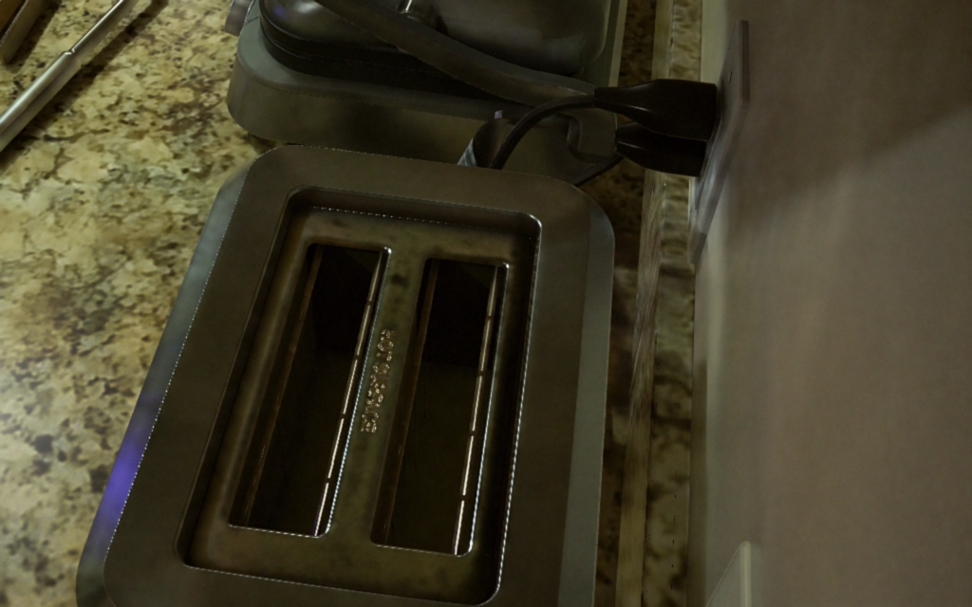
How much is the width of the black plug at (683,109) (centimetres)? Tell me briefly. Close to 2.9 cm.
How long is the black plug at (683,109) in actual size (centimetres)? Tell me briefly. My estimate is 6.3 cm.
